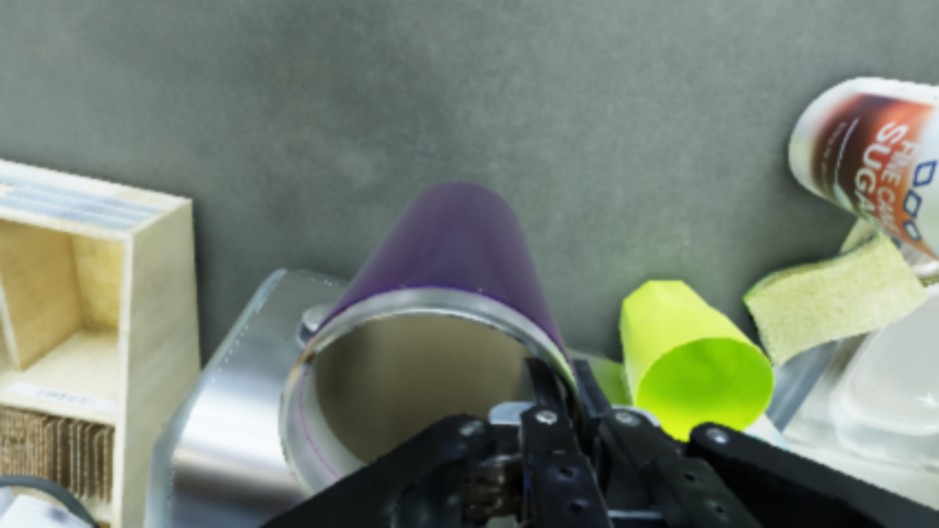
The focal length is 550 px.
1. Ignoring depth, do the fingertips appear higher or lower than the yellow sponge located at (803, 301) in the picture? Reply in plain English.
In the picture, the fingertips appear lower than the yellow sponge located at (803, 301).
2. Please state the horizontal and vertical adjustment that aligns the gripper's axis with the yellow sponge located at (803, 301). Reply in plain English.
Go 0.237 metres to the right and 0.038 metres down.
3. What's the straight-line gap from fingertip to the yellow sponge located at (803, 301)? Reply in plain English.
About 0.344 metres.
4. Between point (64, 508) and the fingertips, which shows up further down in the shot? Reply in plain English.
Point (64, 508) is further down in the shot.
